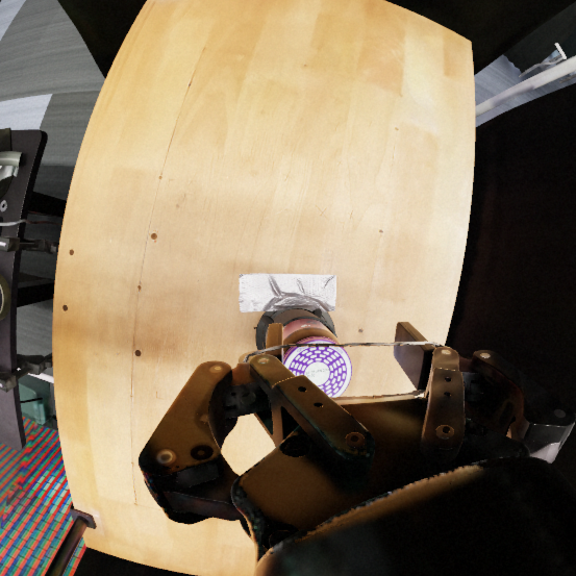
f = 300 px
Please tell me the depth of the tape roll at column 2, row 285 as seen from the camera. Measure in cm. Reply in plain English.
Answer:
I'd say 33.3 cm.
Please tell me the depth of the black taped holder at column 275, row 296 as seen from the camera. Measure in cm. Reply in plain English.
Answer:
I'd say 38.9 cm.
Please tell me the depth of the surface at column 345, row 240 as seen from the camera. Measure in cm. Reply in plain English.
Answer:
I'd say 39.3 cm.
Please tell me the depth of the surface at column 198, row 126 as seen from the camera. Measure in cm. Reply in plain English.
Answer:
I'd say 35.7 cm.
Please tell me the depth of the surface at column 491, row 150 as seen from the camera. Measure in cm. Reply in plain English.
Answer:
I'd say 67.9 cm.
